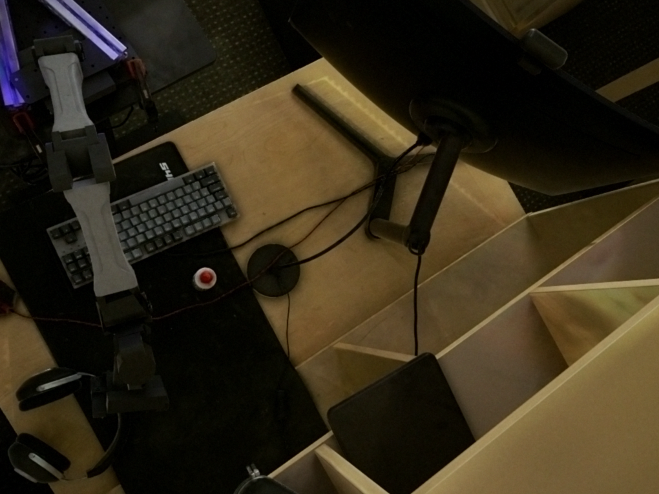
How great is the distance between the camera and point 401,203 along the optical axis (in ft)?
4.472

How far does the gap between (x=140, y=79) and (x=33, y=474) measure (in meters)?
0.794

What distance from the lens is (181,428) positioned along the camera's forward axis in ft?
3.785

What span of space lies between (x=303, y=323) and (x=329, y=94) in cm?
53.8

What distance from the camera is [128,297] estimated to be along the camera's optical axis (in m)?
0.936

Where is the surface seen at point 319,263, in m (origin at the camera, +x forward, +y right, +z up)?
(1.289, -0.023, -0.036)

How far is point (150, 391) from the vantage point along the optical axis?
0.949 m

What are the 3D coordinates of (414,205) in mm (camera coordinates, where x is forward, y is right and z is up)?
(1372, 204, 101)

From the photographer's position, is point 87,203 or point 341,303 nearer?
point 87,203

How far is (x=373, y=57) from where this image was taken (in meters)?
1.024

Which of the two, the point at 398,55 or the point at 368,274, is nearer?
the point at 398,55

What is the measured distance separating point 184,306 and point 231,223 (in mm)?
204

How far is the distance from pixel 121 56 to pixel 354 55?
50.6 cm

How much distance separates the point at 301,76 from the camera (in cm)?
132.9

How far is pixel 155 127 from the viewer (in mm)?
1410

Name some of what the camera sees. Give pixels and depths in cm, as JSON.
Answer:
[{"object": "black computer monitor", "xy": [415, 80], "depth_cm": 99.4}, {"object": "headphones", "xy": [31, 457], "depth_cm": 99.3}, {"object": "inline cord switch", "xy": [280, 395], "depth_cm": 119.3}]

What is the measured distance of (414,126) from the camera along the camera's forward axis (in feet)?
3.773

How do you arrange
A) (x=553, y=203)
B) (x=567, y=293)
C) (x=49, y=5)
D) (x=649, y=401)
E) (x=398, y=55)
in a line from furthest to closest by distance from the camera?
(x=553, y=203), (x=49, y=5), (x=398, y=55), (x=567, y=293), (x=649, y=401)
